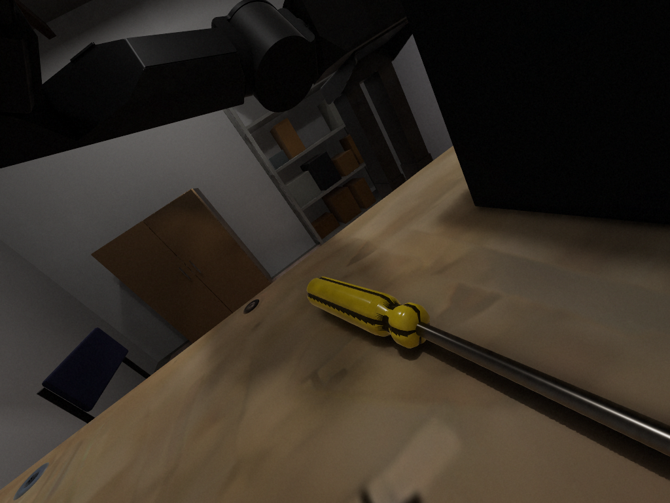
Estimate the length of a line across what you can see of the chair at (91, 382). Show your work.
Real size ≈ 36.7 cm
Endpoints: (65, 410), (125, 348)
Size in pixels = √((125 − 65)² + (410 − 348)²) = 86 px
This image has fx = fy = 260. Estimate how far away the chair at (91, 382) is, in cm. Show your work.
Distance = focal length × real size ÷ size in pixels = 260 × 36.7 ÷ 86 = 111.0 cm
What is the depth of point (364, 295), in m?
0.10
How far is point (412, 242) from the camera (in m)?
0.15
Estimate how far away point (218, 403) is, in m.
0.12
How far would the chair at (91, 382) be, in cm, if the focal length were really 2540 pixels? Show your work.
Distance = focal length × real size ÷ size in pixels = 2540 × 36.7 ÷ 86 = 1083.9 cm
